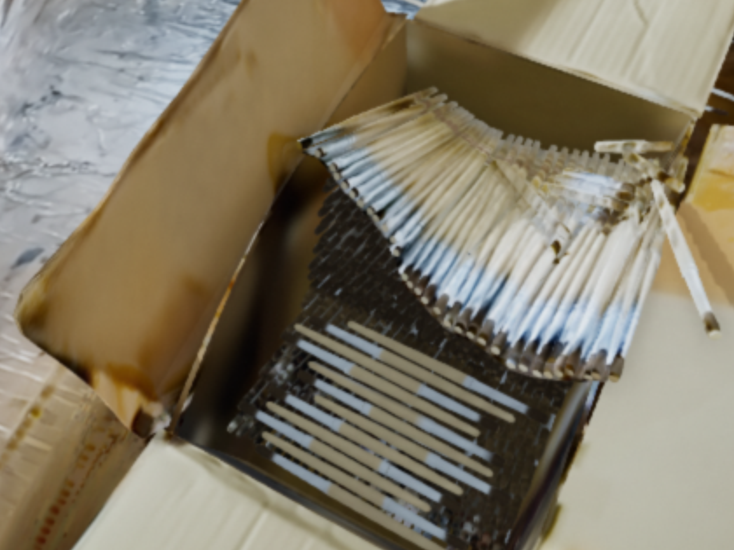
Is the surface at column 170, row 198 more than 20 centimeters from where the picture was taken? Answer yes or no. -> Yes
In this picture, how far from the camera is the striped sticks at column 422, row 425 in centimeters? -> Looking through the camera, the striped sticks at column 422, row 425 is about 41.6 centimeters away.
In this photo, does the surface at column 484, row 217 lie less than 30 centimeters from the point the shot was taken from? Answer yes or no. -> No
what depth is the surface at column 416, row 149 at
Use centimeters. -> The z-distance from the camera to the surface at column 416, row 149 is 45.0 centimeters.
